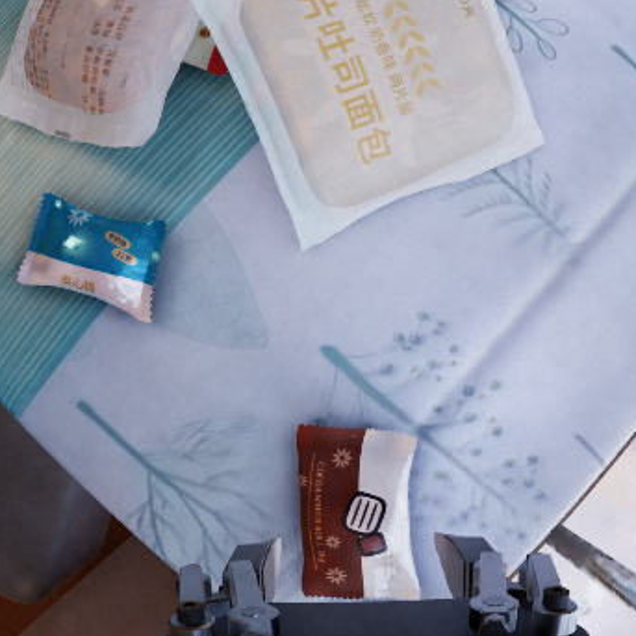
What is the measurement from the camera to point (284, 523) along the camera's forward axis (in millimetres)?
260

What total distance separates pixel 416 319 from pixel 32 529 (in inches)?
24.94

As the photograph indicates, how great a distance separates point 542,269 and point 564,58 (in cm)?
11.8

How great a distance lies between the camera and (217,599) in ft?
0.496

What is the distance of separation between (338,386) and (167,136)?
5.76 inches

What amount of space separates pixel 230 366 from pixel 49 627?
1.483 feet

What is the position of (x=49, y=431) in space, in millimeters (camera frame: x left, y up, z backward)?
(132, -51, -267)

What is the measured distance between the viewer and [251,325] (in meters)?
0.268

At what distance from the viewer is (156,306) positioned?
0.270 metres

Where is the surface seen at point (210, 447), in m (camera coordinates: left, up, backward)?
(0.050, -0.058, -0.264)

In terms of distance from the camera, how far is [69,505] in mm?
676

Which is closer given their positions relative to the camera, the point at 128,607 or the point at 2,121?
the point at 2,121

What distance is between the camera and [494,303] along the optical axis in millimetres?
266

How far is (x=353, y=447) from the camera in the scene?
254 mm

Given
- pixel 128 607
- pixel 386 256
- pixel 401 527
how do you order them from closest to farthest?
pixel 401 527, pixel 386 256, pixel 128 607

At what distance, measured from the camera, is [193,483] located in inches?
10.36

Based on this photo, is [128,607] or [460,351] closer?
[460,351]
